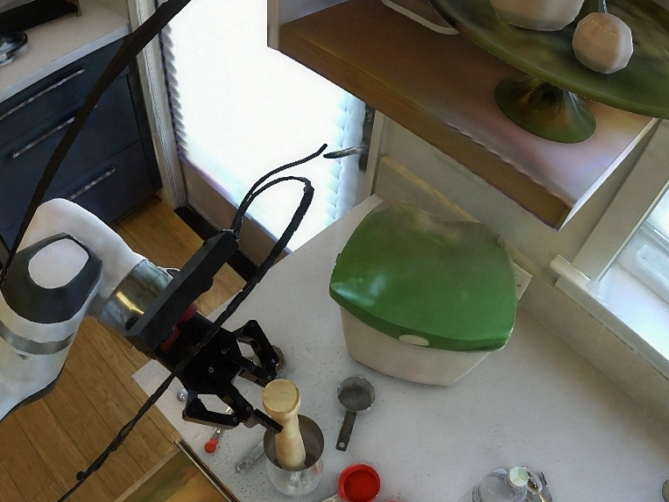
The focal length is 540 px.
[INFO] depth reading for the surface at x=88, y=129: 178 cm.
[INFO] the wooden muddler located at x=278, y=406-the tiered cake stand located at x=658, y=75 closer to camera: The tiered cake stand.
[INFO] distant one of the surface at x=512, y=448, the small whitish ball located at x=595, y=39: The surface at x=512, y=448.
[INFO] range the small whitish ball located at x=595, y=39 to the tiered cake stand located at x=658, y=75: 9 cm.
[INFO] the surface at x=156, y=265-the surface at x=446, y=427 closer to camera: The surface at x=446, y=427.
